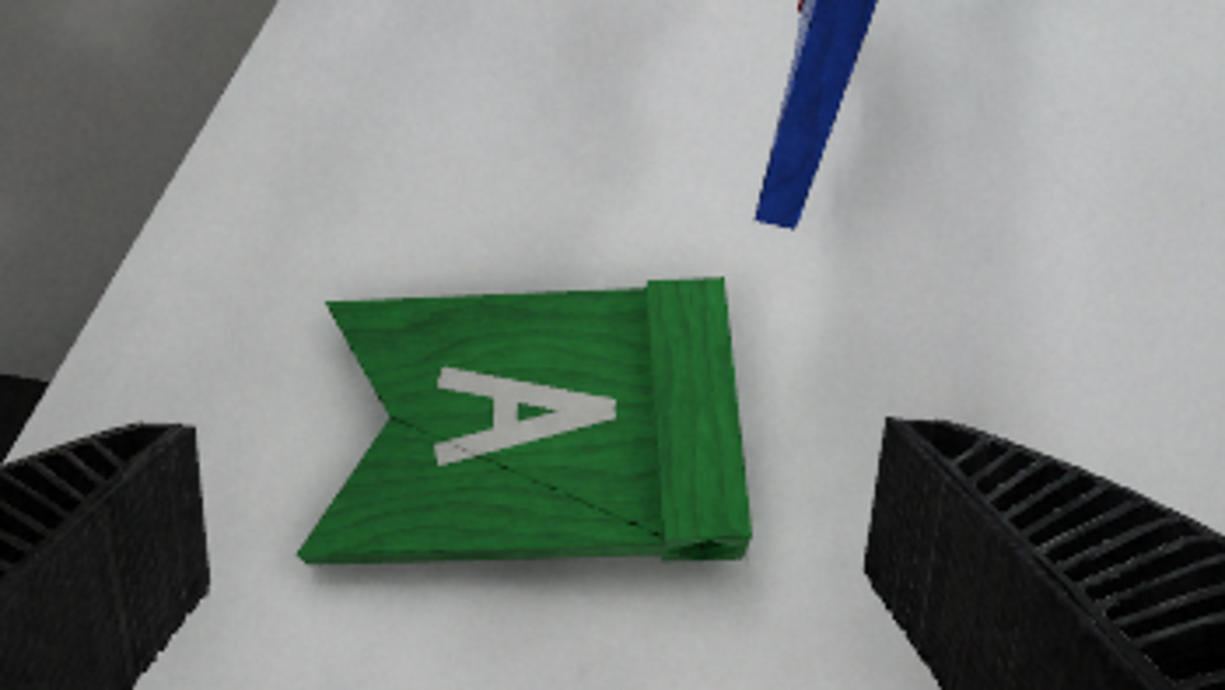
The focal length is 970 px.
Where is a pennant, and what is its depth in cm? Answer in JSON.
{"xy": [617, 390], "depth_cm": 19.0}
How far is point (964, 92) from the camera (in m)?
0.243
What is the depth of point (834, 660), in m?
0.179
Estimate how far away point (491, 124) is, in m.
0.237
